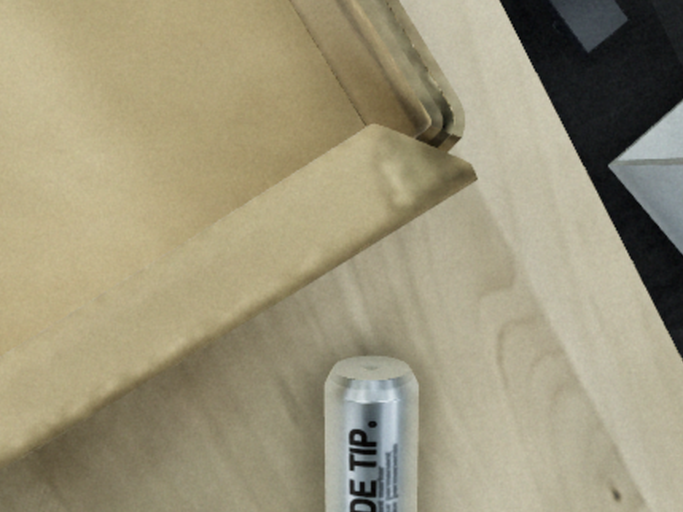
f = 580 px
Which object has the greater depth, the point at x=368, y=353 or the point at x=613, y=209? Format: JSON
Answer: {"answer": "point at x=613, y=209"}
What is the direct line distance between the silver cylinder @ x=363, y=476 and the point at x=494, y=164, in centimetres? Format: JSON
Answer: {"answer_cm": 7.4}
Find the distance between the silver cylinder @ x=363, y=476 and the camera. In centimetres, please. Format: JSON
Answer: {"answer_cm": 11.9}
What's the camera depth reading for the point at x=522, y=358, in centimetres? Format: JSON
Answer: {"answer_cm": 13.5}
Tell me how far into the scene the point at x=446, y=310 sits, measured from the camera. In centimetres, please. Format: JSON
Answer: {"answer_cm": 13.5}
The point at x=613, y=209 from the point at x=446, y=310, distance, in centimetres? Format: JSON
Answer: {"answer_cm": 96.2}
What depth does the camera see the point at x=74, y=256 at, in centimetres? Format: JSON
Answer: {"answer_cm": 13.4}
